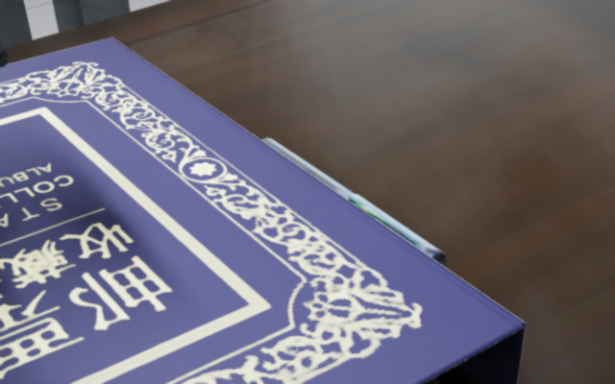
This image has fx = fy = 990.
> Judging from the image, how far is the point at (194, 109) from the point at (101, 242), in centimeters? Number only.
11.9
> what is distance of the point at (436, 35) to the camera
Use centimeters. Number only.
67.8
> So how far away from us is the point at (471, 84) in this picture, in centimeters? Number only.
61.9
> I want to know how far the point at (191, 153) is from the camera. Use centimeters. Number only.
46.2
